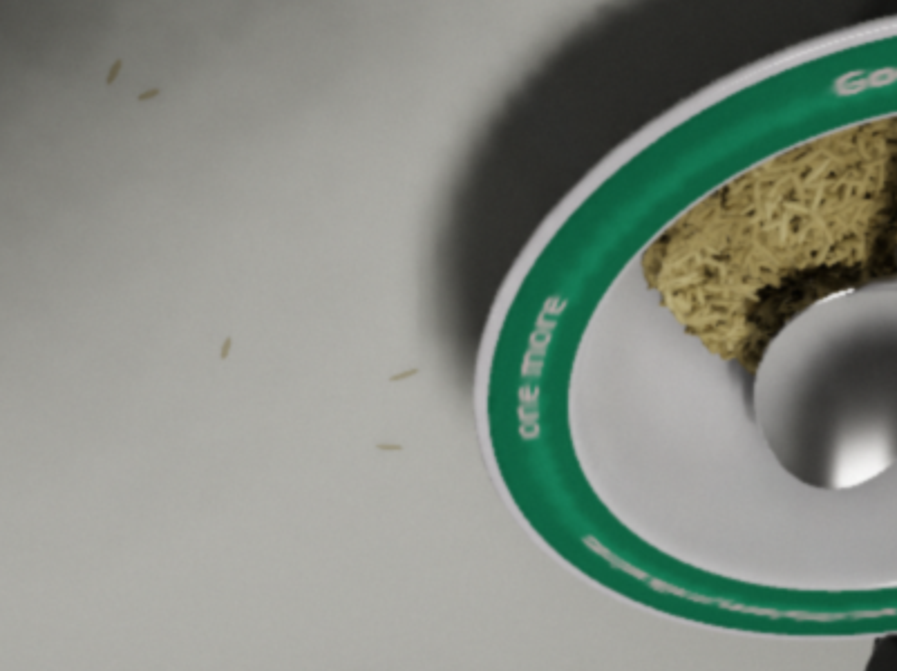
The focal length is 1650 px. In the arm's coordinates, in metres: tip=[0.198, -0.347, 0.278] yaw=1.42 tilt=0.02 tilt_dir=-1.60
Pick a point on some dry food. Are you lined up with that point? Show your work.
Dry food: pixel (795, 182)
Where the gripper would land: above the picture
Gap right in the picture ≈ 0.102 m
Gap up in the picture ≈ -0.083 m
Picture right, in the arm's axes = (cos(yaw), sin(yaw)) = (cos(1.42), sin(1.42)) = (0.150, 0.989)
Picture up, in the arm's axes = (-sin(yaw), cos(yaw)) = (-0.989, 0.150)
Move = gap right * picture right + gap up * picture up = 0.102 * (0.150, 0.989) + (-0.083) * (-0.989, 0.150) = (0.097, 0.088) m
Goal = tip + move = (0.198, -0.347) + (0.097, 0.088) = (0.295, -0.259) m
Distance to move = sqrt(0.097^2 + 0.088^2) = 0.131 m
Lined up (within 0.02 m)? 0.131 >= 0.02, so no
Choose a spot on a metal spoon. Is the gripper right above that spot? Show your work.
Metal spoon: pixel (815, 397)
Where the gripper would land: above the picture
Gap right in the picture ≈ 0.121 m
Gap up in the picture ≈ -0.146 m
Picture right, in the arm's axes = (cos(yaw), sin(yaw)) = (cos(1.42), sin(1.42)) = (0.150, 0.989)
Picture up, in the arm's axes = (-sin(yaw), cos(yaw)) = (-0.989, 0.150)
Move = gap right * picture right + gap up * picture up = 0.121 * (0.150, 0.989) + (-0.146) * (-0.989, 0.150) = (0.163, 0.098) m
Goal = tip + move = (0.198, -0.347) + (0.163, 0.098) = (0.361, -0.249) m
Distance to move = sqrt(0.163^2 + 0.098^2) = 0.190 m
Lined up (within 0.02 m)? 0.190 >= 0.02, so no
